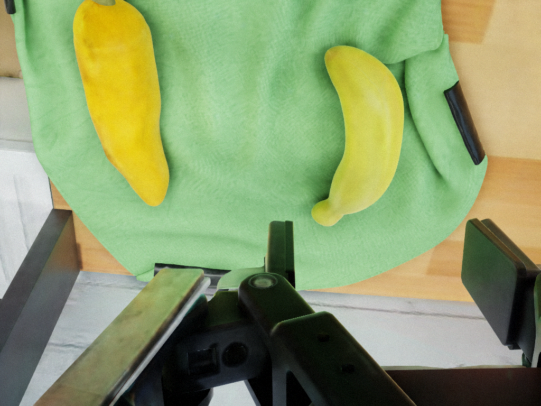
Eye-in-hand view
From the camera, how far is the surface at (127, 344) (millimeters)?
About 95mm.
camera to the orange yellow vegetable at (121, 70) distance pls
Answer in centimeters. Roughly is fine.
Roughly 24cm from the viewpoint.
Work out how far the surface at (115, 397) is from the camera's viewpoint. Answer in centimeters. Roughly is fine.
That's 9cm.
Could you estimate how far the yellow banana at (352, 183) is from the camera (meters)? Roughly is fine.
Somewhere near 0.27m.
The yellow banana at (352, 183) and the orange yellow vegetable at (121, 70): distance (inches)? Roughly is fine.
Around 5in, point to point.
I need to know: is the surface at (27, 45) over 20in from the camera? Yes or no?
No
